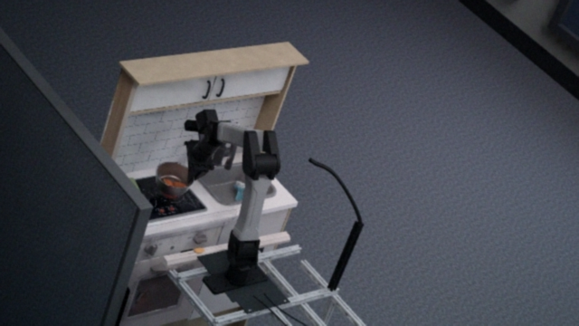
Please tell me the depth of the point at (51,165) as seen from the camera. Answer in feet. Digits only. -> 13.7
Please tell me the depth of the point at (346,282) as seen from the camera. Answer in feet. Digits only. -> 17.7
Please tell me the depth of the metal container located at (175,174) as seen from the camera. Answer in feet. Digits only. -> 14.4
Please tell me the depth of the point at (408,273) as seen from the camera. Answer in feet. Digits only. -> 18.3
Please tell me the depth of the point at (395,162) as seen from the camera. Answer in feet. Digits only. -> 20.3
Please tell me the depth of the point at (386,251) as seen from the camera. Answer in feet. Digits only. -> 18.5
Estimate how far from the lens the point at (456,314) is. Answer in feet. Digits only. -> 17.9
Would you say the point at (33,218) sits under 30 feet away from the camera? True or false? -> true
